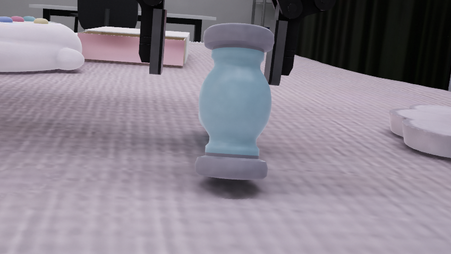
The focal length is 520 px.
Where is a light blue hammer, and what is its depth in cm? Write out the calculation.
Position in the image: (247, 95)
Edges: (230, 178), (239, 23)
Size in the image = √((239 - 230)² + (178 - 23)²) = 155 px
Real size ≈ 6.9 cm
Depth = focal length × real size / size in the image = 520 × 6.9 / 155 = 23.1 cm
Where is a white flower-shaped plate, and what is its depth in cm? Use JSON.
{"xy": [425, 126], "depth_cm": 34.1}
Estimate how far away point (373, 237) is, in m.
0.198
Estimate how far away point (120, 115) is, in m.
0.383
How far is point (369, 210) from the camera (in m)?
0.226
